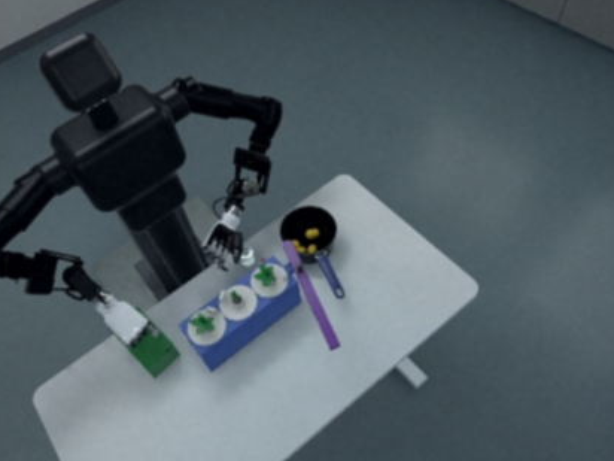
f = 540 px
the pot at pixel (310, 217) or the green plant at pixel (213, 328) farther away = The pot
the blue box at pixel (274, 312) or pixel (556, 302) farther away = Pixel (556, 302)
pixel (292, 460) or the white lid at pixel (249, 296) farther away = Pixel (292, 460)
